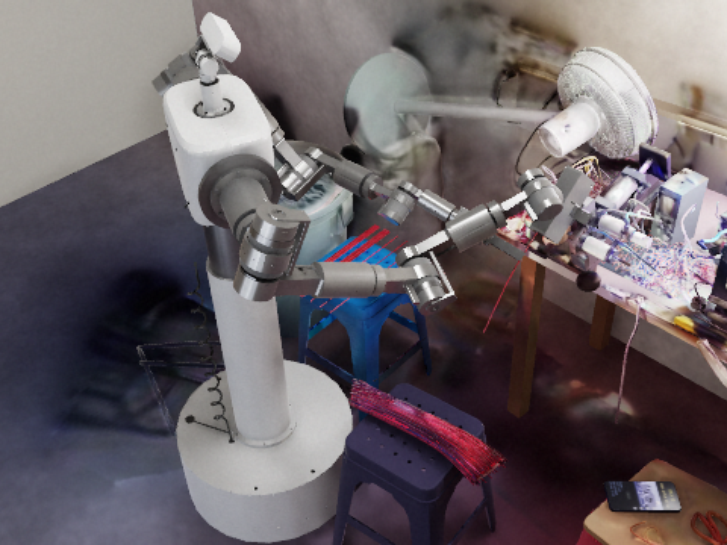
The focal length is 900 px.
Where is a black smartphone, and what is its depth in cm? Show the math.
Location: (653, 500)
Opposite edges: (606, 497), (678, 497)
Apparent size = 678 - 606 = 72 px
True size ~ 16.1 cm
Distance = focal length * true size / apparent size = 900 * 16.1 / 72 = 201.3 cm
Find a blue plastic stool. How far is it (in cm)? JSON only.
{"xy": [358, 320], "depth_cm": 267.5}
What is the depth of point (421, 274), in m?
1.896
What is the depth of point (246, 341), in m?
2.277
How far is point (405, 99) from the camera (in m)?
3.174
